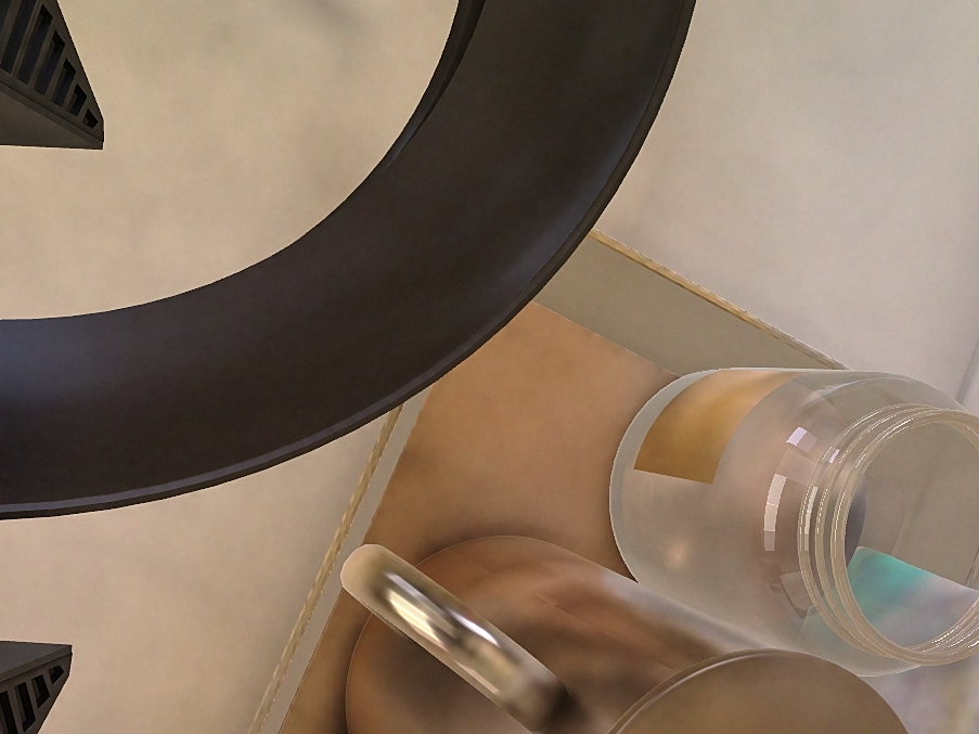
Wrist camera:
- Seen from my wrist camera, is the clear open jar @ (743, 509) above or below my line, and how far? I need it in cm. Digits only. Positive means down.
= 2.9
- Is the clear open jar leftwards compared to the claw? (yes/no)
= no
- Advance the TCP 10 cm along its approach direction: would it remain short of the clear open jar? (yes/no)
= yes
